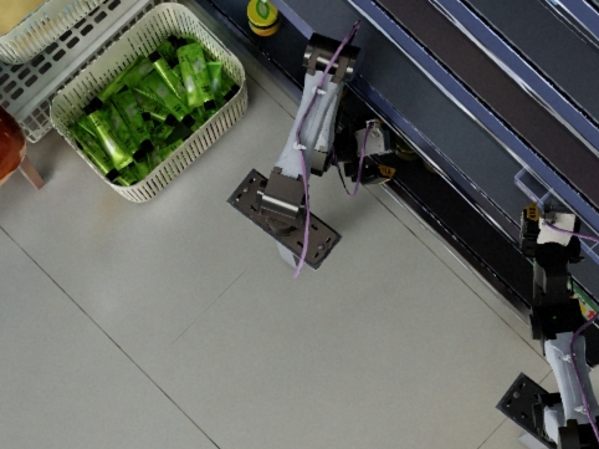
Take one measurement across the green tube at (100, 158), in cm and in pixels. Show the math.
Real size: about 15.3 cm
Edge pixels: (72, 123), (116, 179)
Size in pixels = sqrt((116 - 72)^2 + (179 - 123)^2) = 71 px
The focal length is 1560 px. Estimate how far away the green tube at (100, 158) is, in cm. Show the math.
Distance from the camera = focal length * real size / size in pixels = 1560 * 15.3 / 71 = 336.2 cm
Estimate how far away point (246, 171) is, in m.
3.354
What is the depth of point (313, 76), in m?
2.765
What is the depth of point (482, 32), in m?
2.066
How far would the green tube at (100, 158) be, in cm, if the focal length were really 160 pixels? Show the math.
Distance from the camera = focal length * real size / size in pixels = 160 * 15.3 / 71 = 34.5 cm
